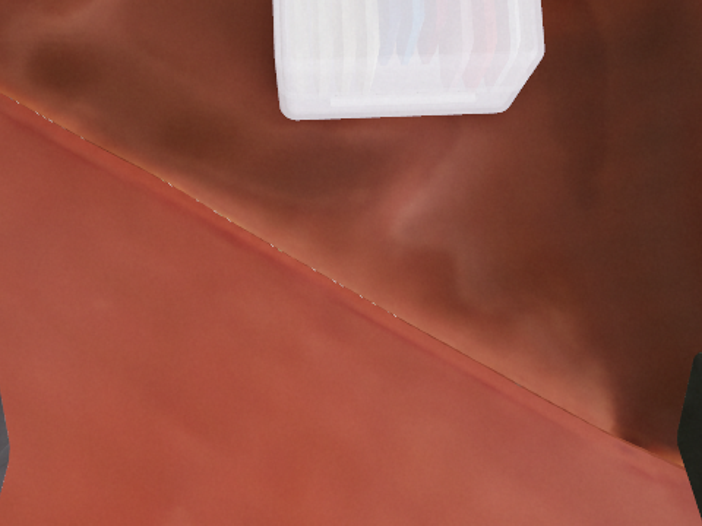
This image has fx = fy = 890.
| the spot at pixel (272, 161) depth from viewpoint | 20.8 cm |
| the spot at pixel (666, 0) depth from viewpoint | 21.5 cm |
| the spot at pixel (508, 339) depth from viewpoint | 20.1 cm |
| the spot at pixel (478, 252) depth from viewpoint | 20.4 cm |
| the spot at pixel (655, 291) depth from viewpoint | 20.7 cm |
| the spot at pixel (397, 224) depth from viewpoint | 20.6 cm |
